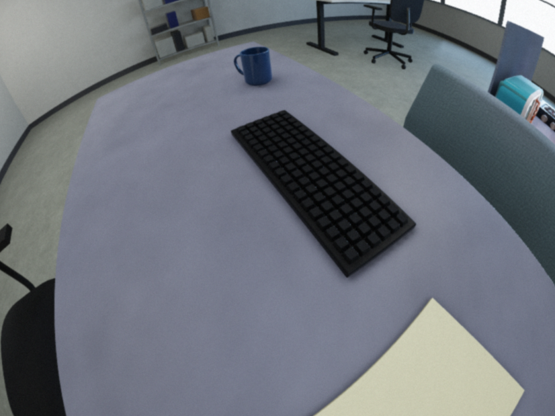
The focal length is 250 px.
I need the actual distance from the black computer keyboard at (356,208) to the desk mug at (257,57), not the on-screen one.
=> The direct distance between the black computer keyboard at (356,208) and the desk mug at (257,57) works out to 48.0 centimeters.
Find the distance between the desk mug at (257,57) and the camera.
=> From the lens, the desk mug at (257,57) is about 56.9 centimeters away.
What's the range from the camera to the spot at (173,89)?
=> By my estimate, the spot at (173,89) is 70.5 centimeters from the camera.
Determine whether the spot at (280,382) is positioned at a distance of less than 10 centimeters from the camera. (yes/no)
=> no
